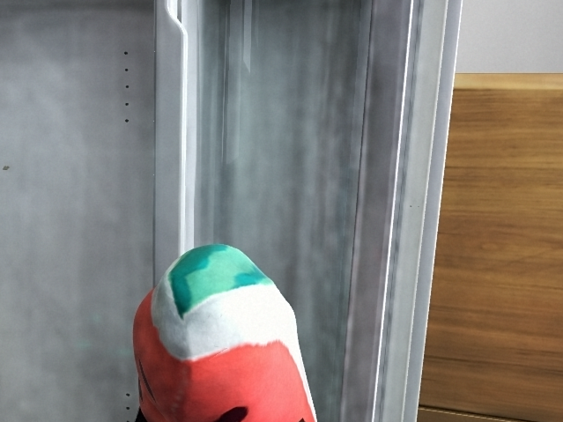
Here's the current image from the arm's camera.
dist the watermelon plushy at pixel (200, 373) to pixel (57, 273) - 30.2 centimetres
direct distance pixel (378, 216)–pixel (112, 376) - 27.7 centimetres
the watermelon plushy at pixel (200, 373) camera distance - 8.0 centimetres
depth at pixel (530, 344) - 46.5 centimetres
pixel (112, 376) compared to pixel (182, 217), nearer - Pixel (182, 217)
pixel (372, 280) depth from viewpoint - 20.6 centimetres
